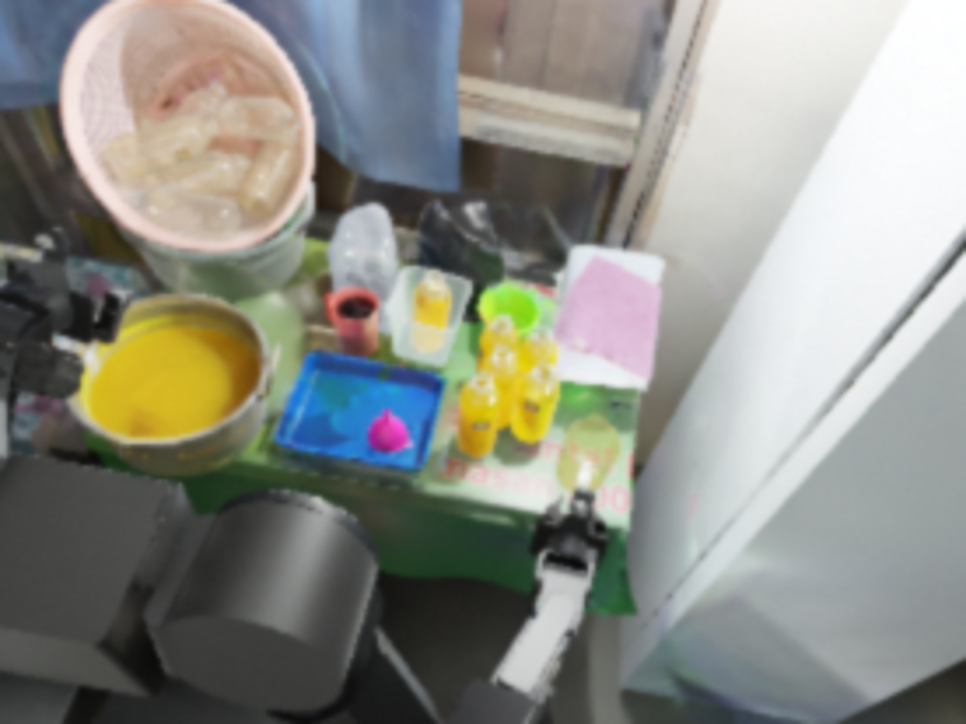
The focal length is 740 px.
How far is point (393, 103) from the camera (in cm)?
123.0
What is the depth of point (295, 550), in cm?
47.1
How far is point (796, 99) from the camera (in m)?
1.201
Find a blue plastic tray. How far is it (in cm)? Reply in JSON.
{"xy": [365, 389], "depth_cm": 123.8}
